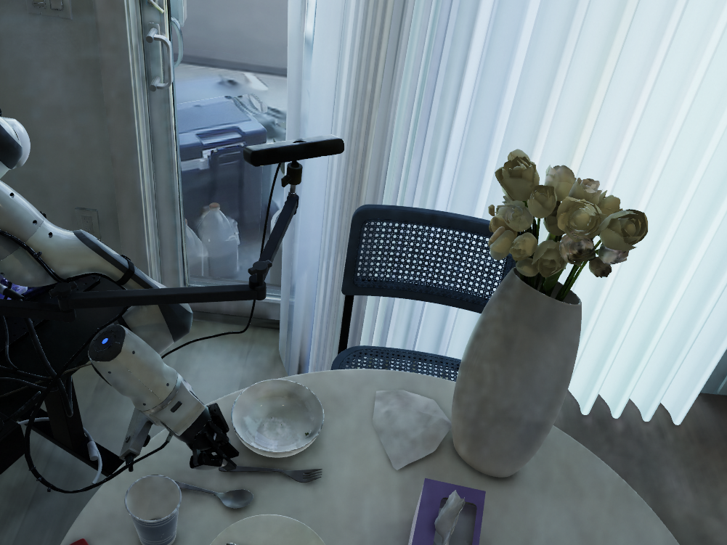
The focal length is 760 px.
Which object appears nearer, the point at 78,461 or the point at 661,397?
the point at 78,461

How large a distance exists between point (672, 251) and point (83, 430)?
1807 mm

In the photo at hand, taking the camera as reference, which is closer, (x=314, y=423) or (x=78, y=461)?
(x=314, y=423)

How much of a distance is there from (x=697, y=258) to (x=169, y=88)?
158.6cm

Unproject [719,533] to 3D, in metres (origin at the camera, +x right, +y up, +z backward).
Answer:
(1.089, -0.801, -2.346)

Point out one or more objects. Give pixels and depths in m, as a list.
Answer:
- white bowl [290, 411]: 1.510 m
- vase [497, 405]: 1.317 m
- cream flowers [597, 210]: 1.102 m
- chair [473, 227]: 1.932 m

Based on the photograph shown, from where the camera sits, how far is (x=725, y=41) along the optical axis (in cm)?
188.6

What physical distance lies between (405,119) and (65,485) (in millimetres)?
1434

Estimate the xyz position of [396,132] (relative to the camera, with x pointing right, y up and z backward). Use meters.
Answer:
(0.089, 0.384, -2.089)

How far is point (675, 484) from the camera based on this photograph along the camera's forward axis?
2.470 meters

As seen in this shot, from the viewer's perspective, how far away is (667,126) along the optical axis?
77.17 inches

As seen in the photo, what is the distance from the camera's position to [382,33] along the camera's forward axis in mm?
1767

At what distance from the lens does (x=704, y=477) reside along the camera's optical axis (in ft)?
8.225

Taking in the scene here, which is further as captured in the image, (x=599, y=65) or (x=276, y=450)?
(x=599, y=65)

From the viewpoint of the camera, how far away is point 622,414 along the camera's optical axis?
105.29 inches

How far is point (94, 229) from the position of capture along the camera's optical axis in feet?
7.901

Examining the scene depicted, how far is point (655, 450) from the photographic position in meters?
2.569

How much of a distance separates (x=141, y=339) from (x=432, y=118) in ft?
3.798
